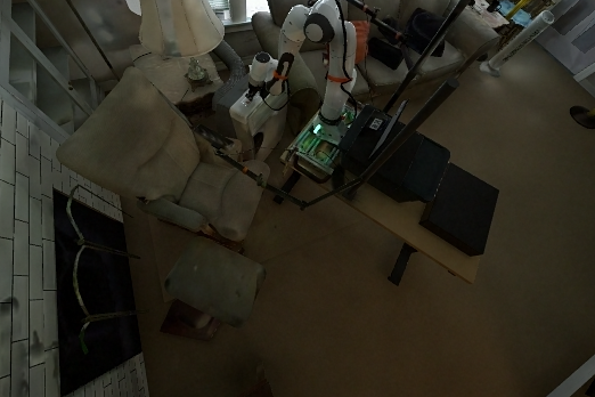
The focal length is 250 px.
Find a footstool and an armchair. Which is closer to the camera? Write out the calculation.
Footstool: pixel (218, 290), depth ≈ 138.9 cm
Armchair: pixel (189, 187), depth ≈ 166.1 cm
Compare the depths: 138.9 < 166.1
Closer to the camera: footstool
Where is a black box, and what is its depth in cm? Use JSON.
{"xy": [463, 228], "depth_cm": 126.8}
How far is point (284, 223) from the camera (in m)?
2.05
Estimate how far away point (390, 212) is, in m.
1.36
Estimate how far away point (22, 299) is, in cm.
87.0
